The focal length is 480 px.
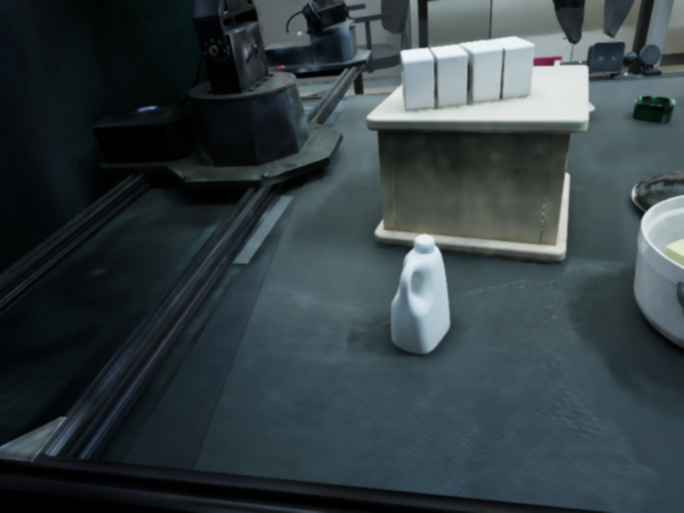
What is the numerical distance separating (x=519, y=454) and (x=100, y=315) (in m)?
0.31

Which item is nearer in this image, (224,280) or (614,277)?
(614,277)

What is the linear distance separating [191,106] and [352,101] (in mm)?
348

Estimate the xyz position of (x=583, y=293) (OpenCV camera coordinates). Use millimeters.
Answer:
(166, 25, 331)

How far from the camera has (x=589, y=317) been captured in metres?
0.31

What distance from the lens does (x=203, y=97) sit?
0.52 m

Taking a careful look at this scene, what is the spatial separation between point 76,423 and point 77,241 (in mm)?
259

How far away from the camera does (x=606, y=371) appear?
27.2cm

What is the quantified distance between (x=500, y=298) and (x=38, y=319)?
35.4cm

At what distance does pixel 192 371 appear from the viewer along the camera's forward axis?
313 mm

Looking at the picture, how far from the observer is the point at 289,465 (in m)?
0.25

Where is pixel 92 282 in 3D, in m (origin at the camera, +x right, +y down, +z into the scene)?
(-0.217, 0.023, 0.421)

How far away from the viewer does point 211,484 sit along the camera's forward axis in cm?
22.1

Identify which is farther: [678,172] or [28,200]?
[28,200]

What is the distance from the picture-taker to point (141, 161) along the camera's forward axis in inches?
22.95

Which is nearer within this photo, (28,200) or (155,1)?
(28,200)

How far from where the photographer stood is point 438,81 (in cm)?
34.5
